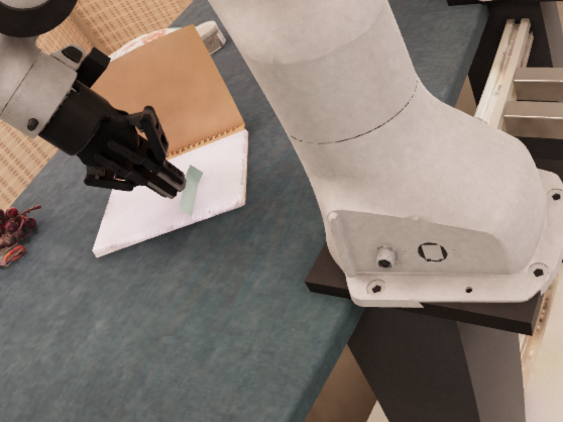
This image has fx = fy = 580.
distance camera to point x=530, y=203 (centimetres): 41.2
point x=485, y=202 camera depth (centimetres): 39.8
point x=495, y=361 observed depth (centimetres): 60.1
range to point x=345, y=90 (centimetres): 37.0
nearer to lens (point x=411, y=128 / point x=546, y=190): point x=411, y=128
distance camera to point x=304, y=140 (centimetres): 41.5
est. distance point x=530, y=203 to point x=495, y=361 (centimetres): 25.8
